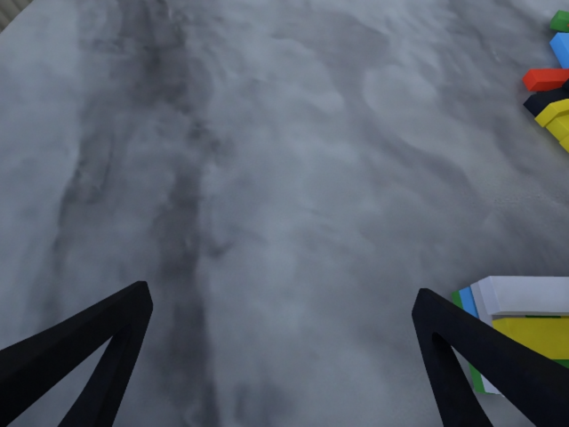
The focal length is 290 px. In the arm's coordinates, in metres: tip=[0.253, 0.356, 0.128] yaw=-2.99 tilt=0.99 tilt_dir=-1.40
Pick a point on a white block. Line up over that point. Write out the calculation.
White block: at (547, 302)
Going straight down, the gripper lands at: (285, 320)
Offset right in the image ≈ 0.118 m
Offset up in the image ≈ 0.004 m
Image right, in the arm's axes = (cos(yaw), sin(yaw)) = (cos(-2.99), sin(-2.99)) = (-0.989, -0.151)
Image up, in the arm's axes = (-sin(yaw), cos(yaw)) = (0.151, -0.989)
Move = offset right × image right + offset up × image up = 0.118 × (-0.989, -0.151) + 0.004 × (0.151, -0.989) = (-0.116, -0.022) m
Target = tip + move = (0.253, 0.356) + (-0.116, -0.022) = (0.137, 0.334) m
Distance to move = √((-0.116)² + (-0.022)²) = 0.118 m
Lined up before the move (within 0.02 m)? 0.118 ≥ 0.02, so no
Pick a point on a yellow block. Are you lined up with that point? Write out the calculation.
Yellow block: at (554, 108)
Going straight down, the gripper lands at: (285, 320)
Offset right in the image ≈ 0.203 m
Offset up in the image ≈ 0.155 m
Image right, in the arm's axes = (cos(yaw), sin(yaw)) = (cos(-2.99), sin(-2.99)) = (-0.989, -0.151)
Image up, in the arm's axes = (-sin(yaw), cos(yaw)) = (0.151, -0.989)
Move = offset right × image right + offset up × image up = 0.203 × (-0.989, -0.151) + 0.155 × (0.151, -0.989) = (-0.177, -0.184) m
Target = tip + move = (0.253, 0.356) + (-0.177, -0.184) = (0.076, 0.172) m
Distance to move = √((-0.177)² + (-0.184)²) = 0.255 m
Lined up (within 0.02 m)? 0.255 ≥ 0.02, so no
